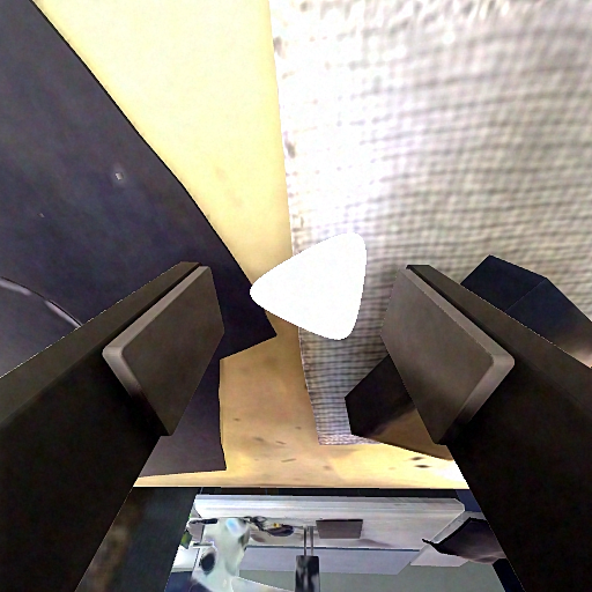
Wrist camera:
lateral move to align with the spot at (526, 5) (cm; use signs: + is right) = 5
EE-frame delta to the spot at (46, 322) (cm; use signs: + is right and up and forward) = [-12, -2, 2]
lateral and vertical end effector move to the spot at (472, 238) (cm; count right and up as positive) = [6, 2]
Wrist camera up/down from the gripper axis toward the spot at (526, 5) = up
